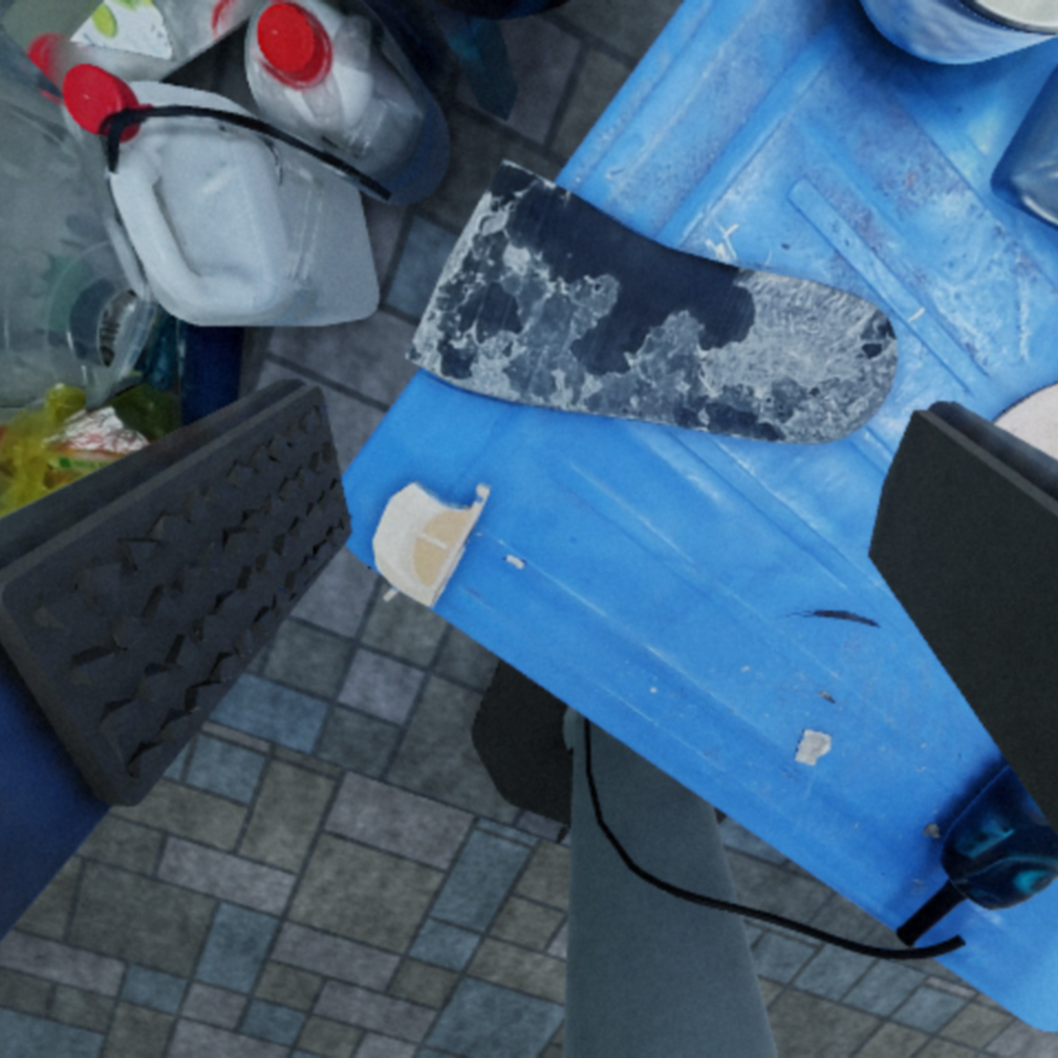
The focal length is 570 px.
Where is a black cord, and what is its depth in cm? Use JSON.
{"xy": [726, 907], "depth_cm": 38.2}
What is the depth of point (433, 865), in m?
1.030
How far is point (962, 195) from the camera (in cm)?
24.4
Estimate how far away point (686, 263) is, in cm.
24.6
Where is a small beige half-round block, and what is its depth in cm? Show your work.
Pixel: (402, 543)
Endpoints: (381, 518), (462, 553)
Span in the image = √((462 - 381)² + (553 - 518)²) = 88 px
Real span ≈ 4.3 cm
Depth = focal length × real span / span in the image = 570 × 4.3 / 88 = 27.9 cm
